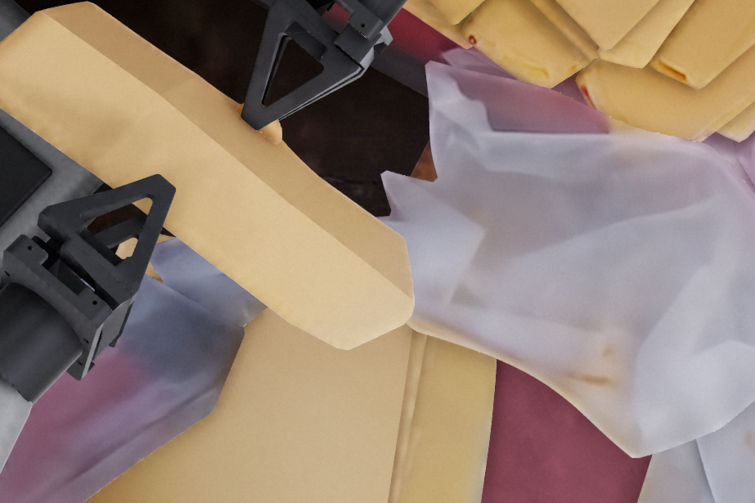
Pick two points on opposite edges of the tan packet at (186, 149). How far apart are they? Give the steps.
True size ≈ 29.9 cm
Opposite edges: (20, 26), (410, 315)
Size in pixels = √((410 - 20)² + (315 - 26)²) = 485 px
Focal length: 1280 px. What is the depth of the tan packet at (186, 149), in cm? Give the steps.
Distance from the camera = focal length · true size / size in pixels = 1280 · 29.9 / 485 = 78.9 cm
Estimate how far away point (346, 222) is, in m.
0.800
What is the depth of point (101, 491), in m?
1.049
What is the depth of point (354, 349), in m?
1.116
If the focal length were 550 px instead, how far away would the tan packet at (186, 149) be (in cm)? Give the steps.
Distance from the camera = focal length · true size / size in pixels = 550 · 29.9 / 485 = 33.9 cm
